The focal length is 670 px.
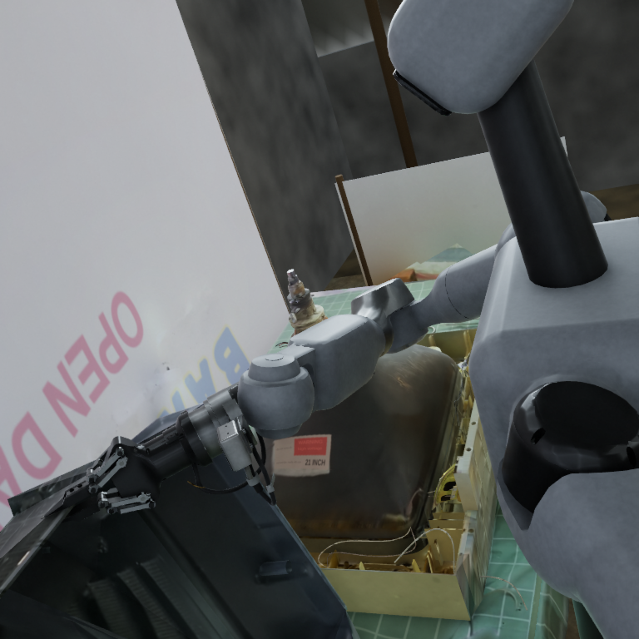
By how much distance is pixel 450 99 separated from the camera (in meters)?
0.585

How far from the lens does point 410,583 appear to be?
3.412ft

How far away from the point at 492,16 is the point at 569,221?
0.198 m

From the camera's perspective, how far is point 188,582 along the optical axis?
90.8 centimetres

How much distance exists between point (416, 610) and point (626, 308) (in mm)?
691

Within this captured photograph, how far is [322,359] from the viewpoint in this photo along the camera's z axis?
2.856 ft

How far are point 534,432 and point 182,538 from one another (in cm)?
57.7

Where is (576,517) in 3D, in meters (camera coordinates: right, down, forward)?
(0.173, 0.133, 0.454)

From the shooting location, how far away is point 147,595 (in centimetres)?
91.8

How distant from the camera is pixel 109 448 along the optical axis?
0.786m

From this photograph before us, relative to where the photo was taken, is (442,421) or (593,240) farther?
(442,421)

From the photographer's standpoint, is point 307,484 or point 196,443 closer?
point 196,443

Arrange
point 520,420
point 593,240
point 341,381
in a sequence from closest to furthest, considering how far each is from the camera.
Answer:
point 520,420 < point 593,240 < point 341,381

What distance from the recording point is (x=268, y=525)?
0.996m

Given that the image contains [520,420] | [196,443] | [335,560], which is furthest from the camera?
[335,560]

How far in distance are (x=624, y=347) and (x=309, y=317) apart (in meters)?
0.760

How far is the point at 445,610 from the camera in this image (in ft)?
3.442

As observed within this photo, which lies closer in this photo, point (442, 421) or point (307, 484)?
point (307, 484)

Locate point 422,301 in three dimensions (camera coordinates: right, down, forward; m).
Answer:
(0.163, -0.028, 1.070)

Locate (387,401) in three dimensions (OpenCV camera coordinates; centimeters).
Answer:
(12.5, 15.1, 123.6)

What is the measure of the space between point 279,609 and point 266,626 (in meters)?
0.029

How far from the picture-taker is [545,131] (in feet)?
1.985

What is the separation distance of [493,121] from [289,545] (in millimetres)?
693
